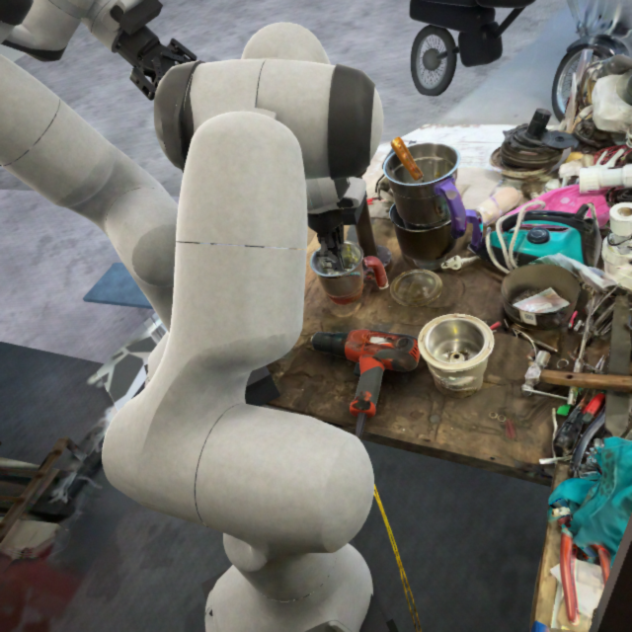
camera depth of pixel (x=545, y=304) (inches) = 42
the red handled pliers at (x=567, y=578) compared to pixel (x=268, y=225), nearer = pixel (x=268, y=225)
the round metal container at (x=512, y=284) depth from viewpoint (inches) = 44
